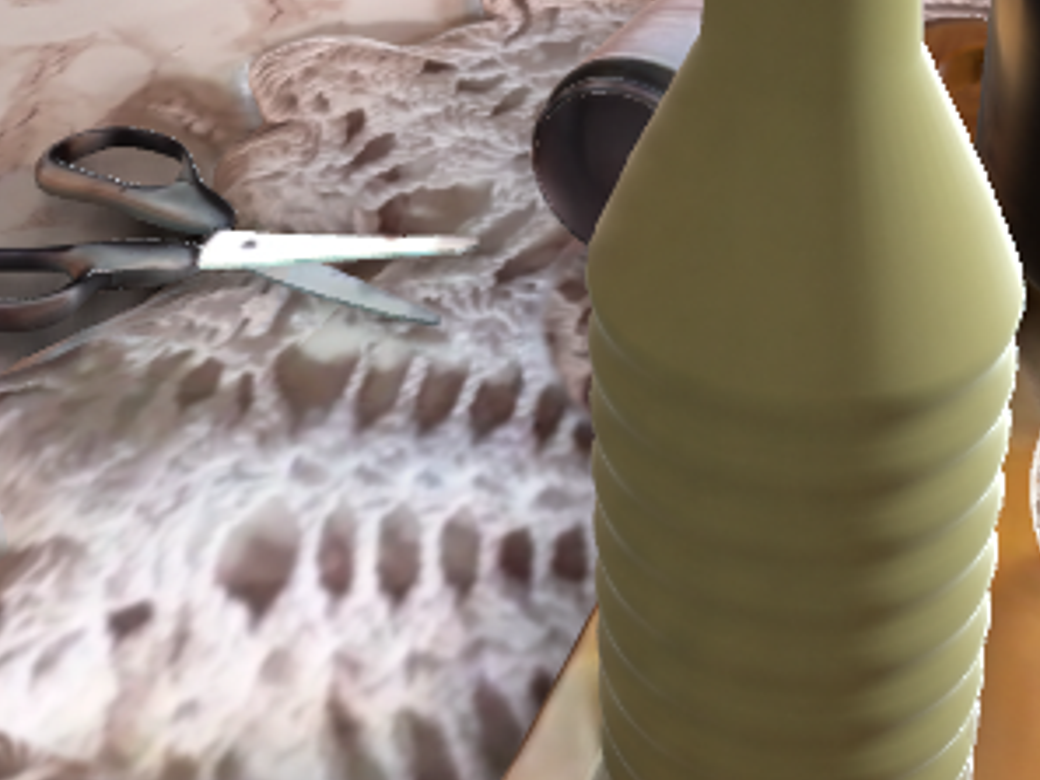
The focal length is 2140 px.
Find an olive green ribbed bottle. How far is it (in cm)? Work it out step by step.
Position in the image: (838, 344)
Edges: (592, 412), (1007, 412)
Size in the image = 1007 - 592 = 415 px
Actual size ~ 5.8 cm
Depth = focal length * actual size / size in the image = 2140 * 5.8 / 415 = 29.9 cm
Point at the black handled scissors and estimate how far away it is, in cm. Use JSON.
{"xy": [82, 271], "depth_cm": 49.7}
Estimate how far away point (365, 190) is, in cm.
52.7
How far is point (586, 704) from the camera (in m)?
0.369
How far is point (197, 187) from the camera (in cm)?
52.2
